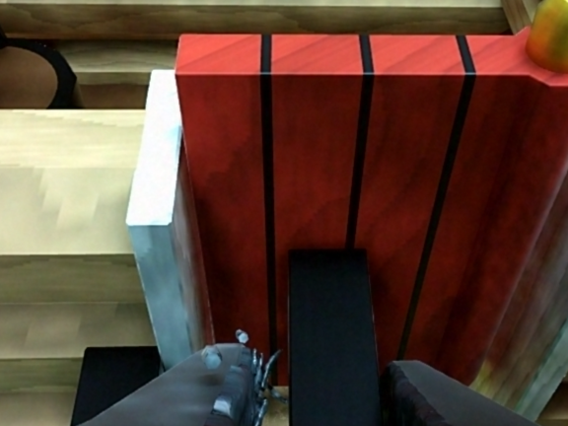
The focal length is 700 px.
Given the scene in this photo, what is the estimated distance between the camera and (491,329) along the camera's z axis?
0.302 feet

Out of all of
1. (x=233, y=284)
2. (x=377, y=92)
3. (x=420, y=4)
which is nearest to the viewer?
(x=377, y=92)

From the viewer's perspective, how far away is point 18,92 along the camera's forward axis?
132mm

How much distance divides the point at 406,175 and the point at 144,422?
38 mm

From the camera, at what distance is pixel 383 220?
7.6 centimetres

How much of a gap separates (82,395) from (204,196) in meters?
0.027

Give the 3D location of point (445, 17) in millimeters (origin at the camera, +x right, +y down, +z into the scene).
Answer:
(39, -48, 169)

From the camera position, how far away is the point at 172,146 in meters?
0.069

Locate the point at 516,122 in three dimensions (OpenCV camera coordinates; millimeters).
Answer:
(22, -8, 65)

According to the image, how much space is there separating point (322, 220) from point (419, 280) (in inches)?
0.66

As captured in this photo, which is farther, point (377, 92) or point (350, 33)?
point (350, 33)

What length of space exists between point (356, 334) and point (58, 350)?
0.036m

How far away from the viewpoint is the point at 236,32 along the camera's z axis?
0.564 ft

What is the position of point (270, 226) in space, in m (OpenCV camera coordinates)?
(-0.001, 0.001, 0.077)

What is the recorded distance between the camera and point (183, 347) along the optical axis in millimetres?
80

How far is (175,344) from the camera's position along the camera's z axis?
0.079 metres

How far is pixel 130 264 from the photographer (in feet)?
0.228

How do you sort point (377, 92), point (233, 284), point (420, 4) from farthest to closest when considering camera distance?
1. point (420, 4)
2. point (233, 284)
3. point (377, 92)

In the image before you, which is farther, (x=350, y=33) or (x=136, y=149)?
(x=350, y=33)

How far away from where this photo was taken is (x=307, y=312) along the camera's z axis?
0.074m

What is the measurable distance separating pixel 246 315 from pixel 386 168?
3.1cm

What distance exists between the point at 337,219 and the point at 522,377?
0.121 ft

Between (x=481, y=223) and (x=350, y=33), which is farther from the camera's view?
(x=350, y=33)
